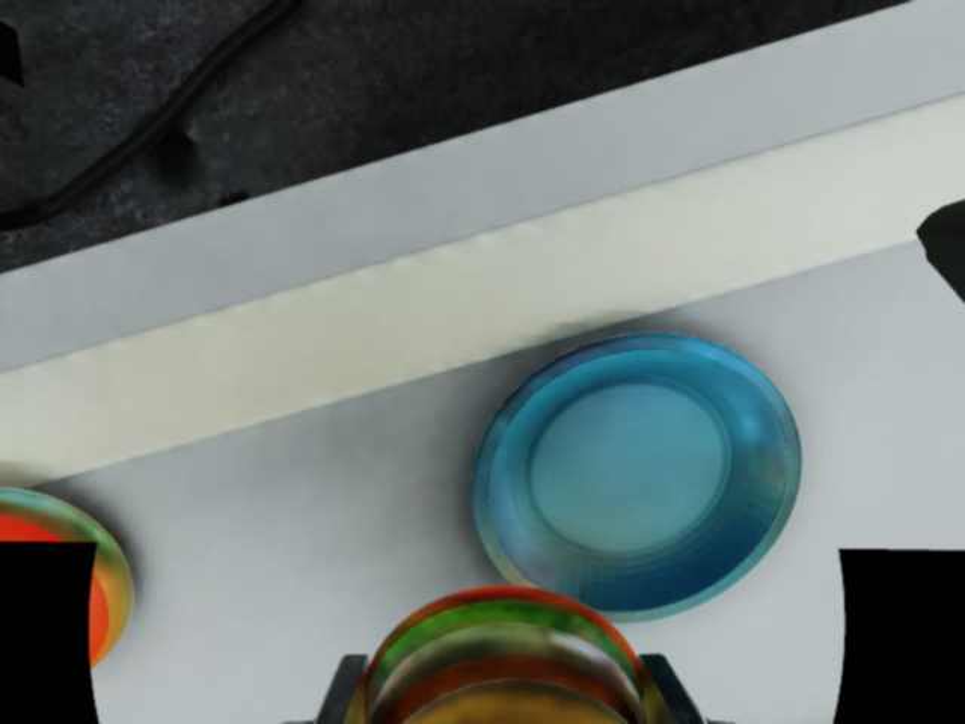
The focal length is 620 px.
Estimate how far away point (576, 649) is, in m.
0.144
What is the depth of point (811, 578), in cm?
21.5
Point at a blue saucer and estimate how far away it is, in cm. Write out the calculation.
Location: (700, 460)
Edges: (493, 416), (782, 530)
Size in the image = sqrt((782 - 493)**2 + (530 - 416)**2) = 311 px
Physical size ~ 9.7 cm
Depth = focal length * physical size / size in the image = 620 * 9.7 / 311 = 19.3 cm
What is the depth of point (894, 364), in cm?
19.6
